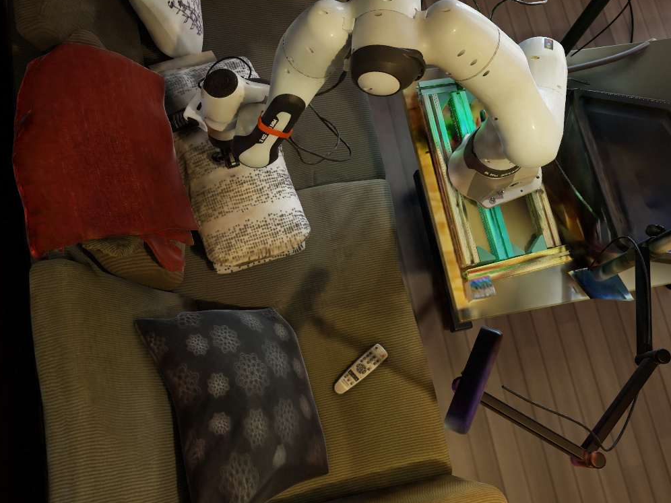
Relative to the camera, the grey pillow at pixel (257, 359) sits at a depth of 1.5 metres.
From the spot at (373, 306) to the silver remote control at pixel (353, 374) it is 0.2 metres.
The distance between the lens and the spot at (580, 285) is 1.5 metres.
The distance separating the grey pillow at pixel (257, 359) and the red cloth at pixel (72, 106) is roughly 0.7 metres.
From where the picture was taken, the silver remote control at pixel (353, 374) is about 1.7 metres away.
